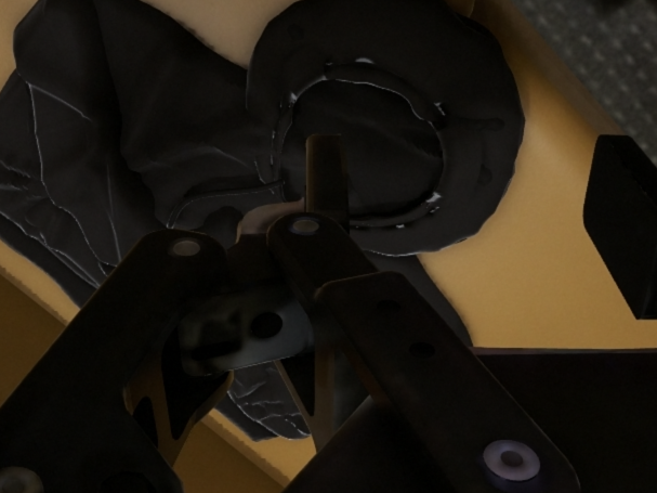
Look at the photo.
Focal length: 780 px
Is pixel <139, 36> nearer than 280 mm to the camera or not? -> no
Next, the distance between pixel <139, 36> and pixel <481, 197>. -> around 279 mm
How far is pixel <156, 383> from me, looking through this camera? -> around 104 mm
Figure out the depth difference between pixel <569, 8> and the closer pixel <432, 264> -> around 318 mm
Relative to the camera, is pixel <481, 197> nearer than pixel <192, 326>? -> no
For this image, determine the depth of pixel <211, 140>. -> around 581 mm
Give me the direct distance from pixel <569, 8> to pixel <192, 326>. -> around 956 mm
